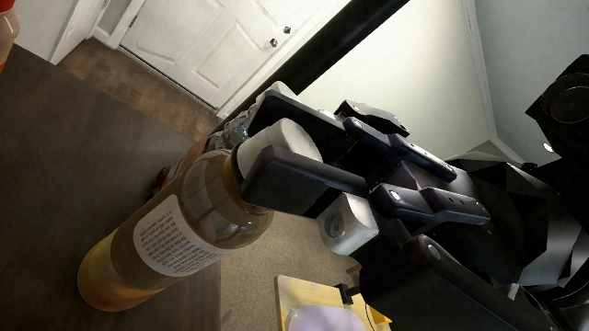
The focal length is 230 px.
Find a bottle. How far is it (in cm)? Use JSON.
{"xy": [179, 228], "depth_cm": 8.7}
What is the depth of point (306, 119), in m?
0.10
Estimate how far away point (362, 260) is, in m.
0.08
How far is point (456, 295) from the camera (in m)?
0.06
